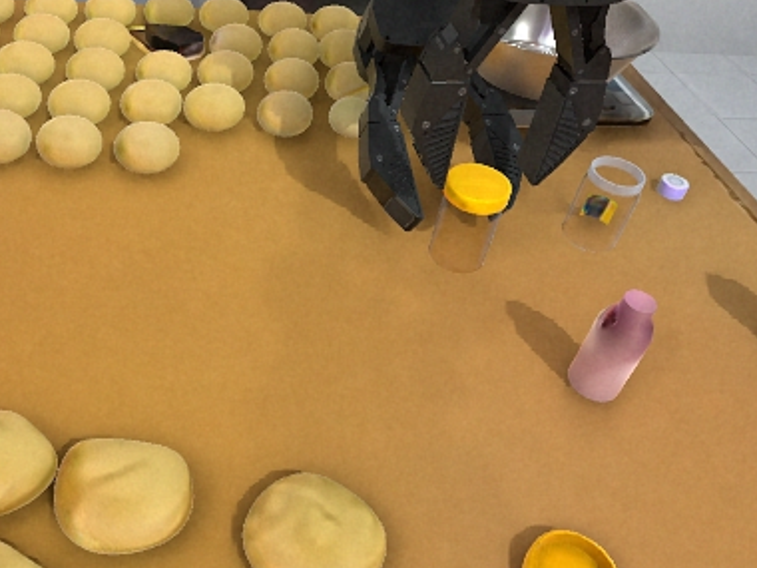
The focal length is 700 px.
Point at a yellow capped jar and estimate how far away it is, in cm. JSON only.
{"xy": [457, 228], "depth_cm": 47.4}
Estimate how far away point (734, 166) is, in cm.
207.6
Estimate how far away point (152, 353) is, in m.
0.422
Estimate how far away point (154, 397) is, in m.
0.399
